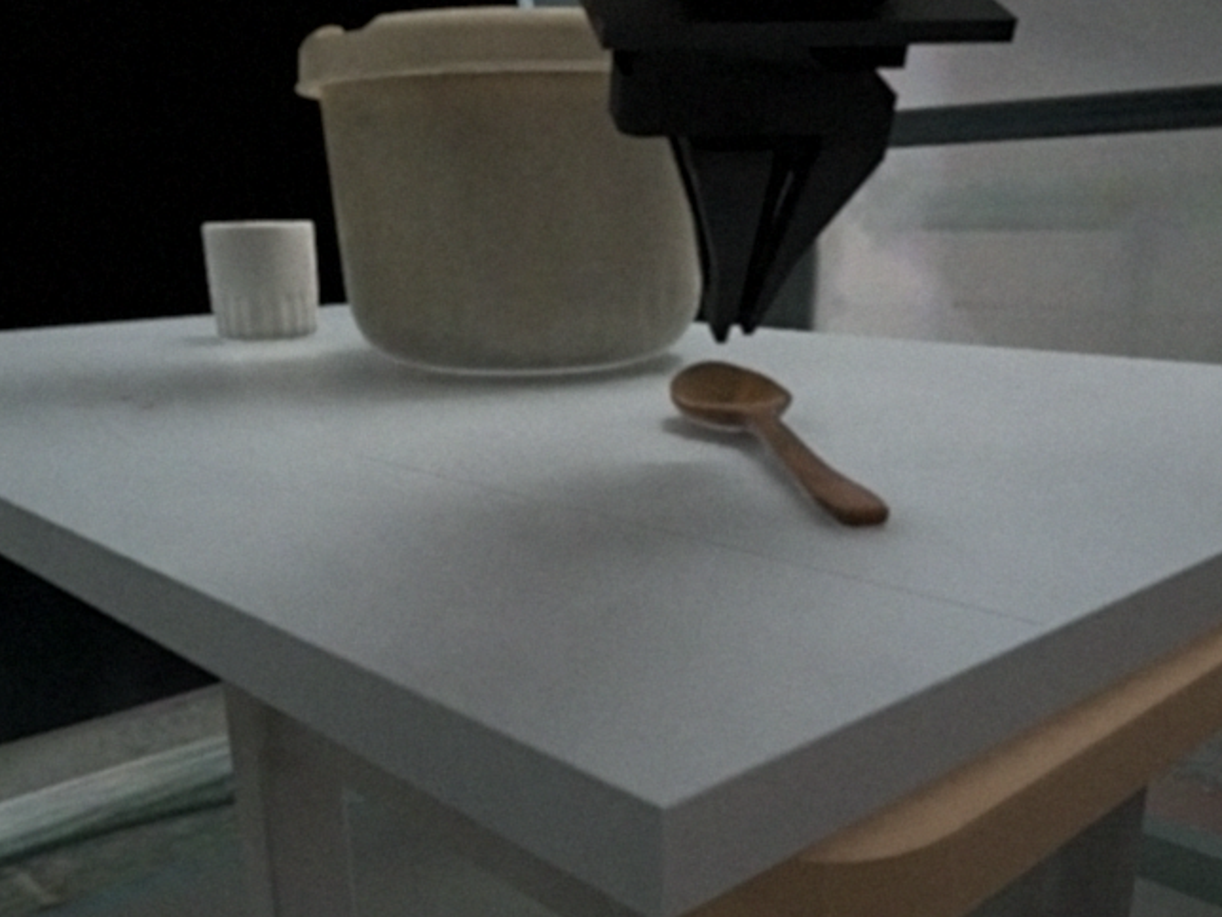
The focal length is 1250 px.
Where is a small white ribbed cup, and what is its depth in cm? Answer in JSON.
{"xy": [264, 310], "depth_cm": 74.4}
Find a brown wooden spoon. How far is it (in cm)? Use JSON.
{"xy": [710, 386], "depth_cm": 47.0}
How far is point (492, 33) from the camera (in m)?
0.502
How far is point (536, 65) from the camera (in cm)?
50.4
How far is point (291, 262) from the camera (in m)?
0.744
